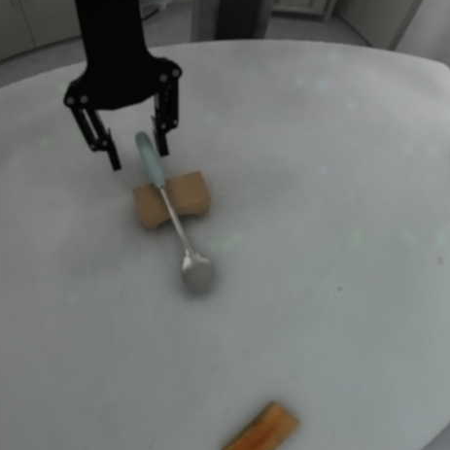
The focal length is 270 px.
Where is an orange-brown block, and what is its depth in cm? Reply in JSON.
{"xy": [261, 429], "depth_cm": 15.5}
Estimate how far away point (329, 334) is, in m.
0.204
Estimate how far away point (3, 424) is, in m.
0.137
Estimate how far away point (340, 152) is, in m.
0.292
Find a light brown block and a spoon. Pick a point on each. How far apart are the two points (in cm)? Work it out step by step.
Light brown block: at (196, 198), depth: about 21.9 cm
Spoon: at (195, 271), depth: about 19.6 cm
Gap in the image plane: about 5.3 cm
Depth gap = 21.9 - 19.6 = 2.3 cm
Straight-line distance = sqrt(gap in the image plane^2 + depth gap^2) = sqrt(5.3^2 + 2.3^2) = 5.8 cm
